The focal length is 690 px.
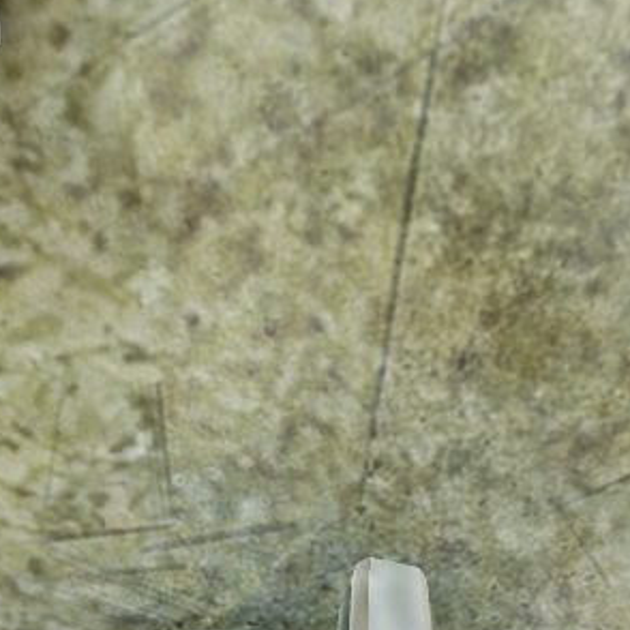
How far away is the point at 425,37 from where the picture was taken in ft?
0.754

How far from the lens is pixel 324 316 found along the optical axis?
0.260 metres

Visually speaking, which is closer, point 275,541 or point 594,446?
point 594,446

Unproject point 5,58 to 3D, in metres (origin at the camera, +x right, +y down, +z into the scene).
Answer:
(-0.101, -0.083, 0.245)

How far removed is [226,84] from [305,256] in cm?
6.2

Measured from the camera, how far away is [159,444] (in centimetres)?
28.3

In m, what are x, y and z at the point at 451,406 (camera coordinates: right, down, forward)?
(0.055, 0.037, 0.266)

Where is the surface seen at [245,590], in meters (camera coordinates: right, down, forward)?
(-0.031, 0.125, 0.301)

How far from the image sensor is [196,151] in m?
0.247

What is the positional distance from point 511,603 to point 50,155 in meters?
0.260

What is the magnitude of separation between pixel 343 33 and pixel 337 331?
101mm

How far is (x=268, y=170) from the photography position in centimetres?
24.7

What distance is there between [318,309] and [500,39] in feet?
0.360

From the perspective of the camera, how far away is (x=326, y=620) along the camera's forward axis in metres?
0.302

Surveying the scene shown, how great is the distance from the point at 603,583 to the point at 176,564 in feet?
0.619

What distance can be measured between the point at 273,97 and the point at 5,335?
0.451 ft

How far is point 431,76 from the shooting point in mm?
233

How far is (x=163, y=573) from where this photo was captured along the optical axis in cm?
30.2

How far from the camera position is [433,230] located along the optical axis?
0.247 m
